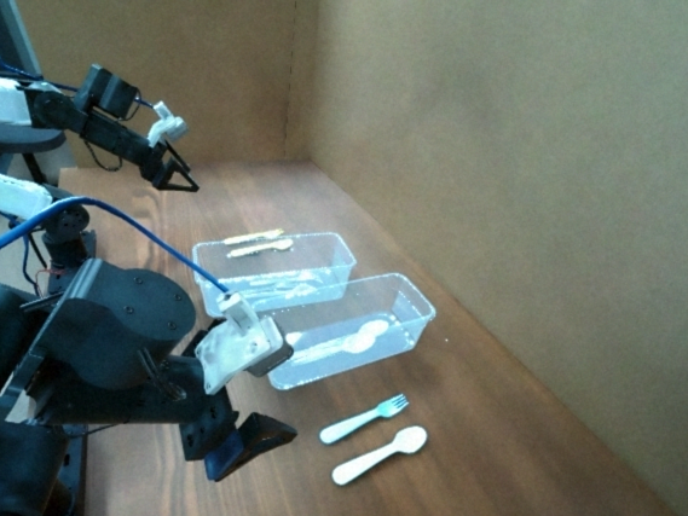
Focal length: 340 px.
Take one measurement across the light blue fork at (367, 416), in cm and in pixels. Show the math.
Physical size ≈ 15.7 cm
Edge pixels: (320, 438), (406, 400)
Apparent size = sqrt((406 - 320)^2 + (438 - 400)^2) = 94 px
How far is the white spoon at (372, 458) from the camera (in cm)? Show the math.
Physical size ≈ 15.9 cm
Edge pixels: (333, 478), (425, 432)
Apparent size = sqrt((425 - 333)^2 + (478 - 432)^2) = 103 px
Distance from the camera = focal length * physical size / apparent size = 340 * 15.9 / 103 = 52.5 cm
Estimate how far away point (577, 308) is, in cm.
56.1
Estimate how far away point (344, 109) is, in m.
1.079
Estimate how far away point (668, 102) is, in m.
0.415
